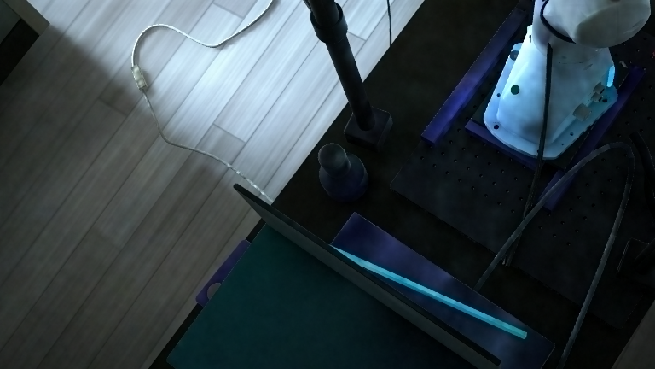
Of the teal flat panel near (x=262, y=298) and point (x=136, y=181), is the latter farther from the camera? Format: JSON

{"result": true}

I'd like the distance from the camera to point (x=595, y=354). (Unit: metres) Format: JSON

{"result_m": 1.17}

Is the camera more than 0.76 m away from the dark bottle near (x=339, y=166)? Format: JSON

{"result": true}

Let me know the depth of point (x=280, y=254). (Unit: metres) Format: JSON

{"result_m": 1.18}

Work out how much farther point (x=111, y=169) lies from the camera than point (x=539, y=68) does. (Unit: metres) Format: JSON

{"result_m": 1.09}

